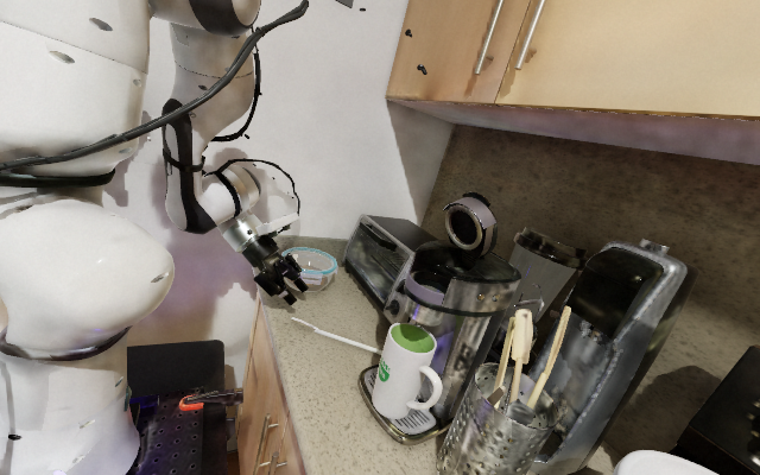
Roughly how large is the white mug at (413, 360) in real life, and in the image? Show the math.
Actual size ≈ 15.7 cm
Edge pixels: (401, 417), (421, 328)
Size in pixels = sqrt((421 - 401)^2 + (417 - 328)^2) = 91 px
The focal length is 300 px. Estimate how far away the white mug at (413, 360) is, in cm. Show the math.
Distance = focal length * actual size / size in pixels = 300 * 15.7 / 91 = 51.8 cm
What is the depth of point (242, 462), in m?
1.028
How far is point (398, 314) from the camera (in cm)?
75.6
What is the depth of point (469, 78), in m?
0.639
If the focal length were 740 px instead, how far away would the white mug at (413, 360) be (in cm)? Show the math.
Distance = focal length * actual size / size in pixels = 740 * 15.7 / 91 = 127.7 cm
